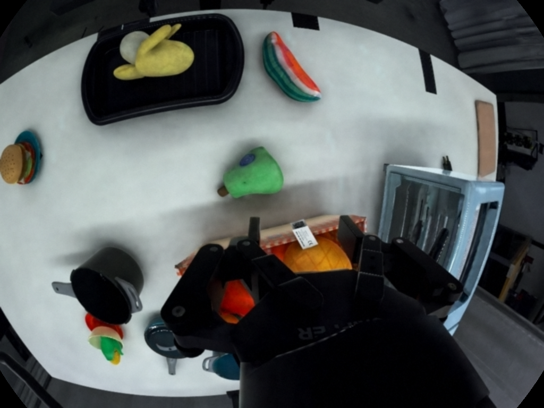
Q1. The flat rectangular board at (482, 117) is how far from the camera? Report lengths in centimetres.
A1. 44.4 cm

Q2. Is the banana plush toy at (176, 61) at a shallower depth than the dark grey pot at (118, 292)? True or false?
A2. true

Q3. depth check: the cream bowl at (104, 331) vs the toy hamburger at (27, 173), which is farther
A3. the cream bowl

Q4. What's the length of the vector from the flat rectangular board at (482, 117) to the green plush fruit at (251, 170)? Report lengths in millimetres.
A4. 777 mm

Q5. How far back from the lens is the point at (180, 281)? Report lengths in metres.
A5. 0.089 m

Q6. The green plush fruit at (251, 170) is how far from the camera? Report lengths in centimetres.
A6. 28.4 cm

